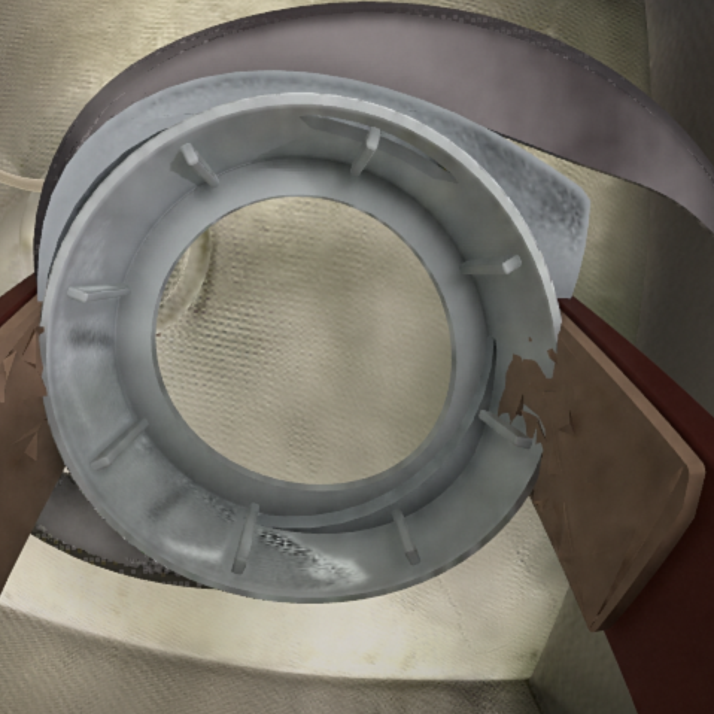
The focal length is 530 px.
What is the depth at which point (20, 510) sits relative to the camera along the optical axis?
4.7 cm

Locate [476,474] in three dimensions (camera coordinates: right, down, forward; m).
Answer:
(0.018, 0.017, 0.076)

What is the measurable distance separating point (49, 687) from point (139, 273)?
0.235 metres

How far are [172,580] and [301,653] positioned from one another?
0.198 meters

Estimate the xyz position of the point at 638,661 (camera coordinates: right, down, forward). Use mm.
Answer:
(28, 29, 40)

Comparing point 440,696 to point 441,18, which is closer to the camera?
point 441,18

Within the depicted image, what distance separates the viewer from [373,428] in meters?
0.224

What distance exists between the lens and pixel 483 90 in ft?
0.189

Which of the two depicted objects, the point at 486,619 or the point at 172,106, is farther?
the point at 486,619

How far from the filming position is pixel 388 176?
0.238 feet

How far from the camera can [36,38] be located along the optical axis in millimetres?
179

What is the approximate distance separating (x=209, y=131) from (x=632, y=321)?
0.735 feet

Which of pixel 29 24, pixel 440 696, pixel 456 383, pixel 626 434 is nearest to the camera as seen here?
pixel 626 434

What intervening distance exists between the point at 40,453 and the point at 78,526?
0.031 metres

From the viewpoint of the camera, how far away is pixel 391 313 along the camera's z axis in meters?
0.215

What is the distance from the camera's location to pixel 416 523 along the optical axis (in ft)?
0.252

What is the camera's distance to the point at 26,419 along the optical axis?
0.049 meters
